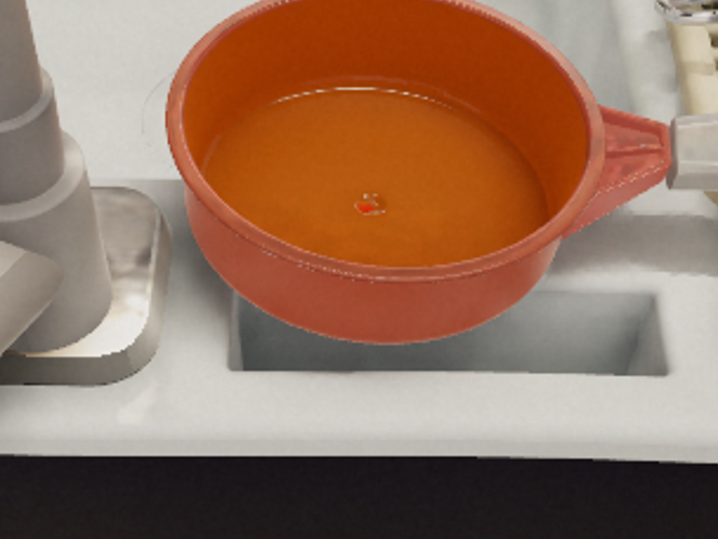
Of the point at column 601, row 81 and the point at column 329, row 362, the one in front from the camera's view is the point at column 329, row 362.
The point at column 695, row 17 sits 0.33m from the camera.
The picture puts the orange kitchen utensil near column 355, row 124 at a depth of 0.32m.
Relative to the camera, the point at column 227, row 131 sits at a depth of 0.32m.
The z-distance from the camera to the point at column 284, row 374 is 0.28m.
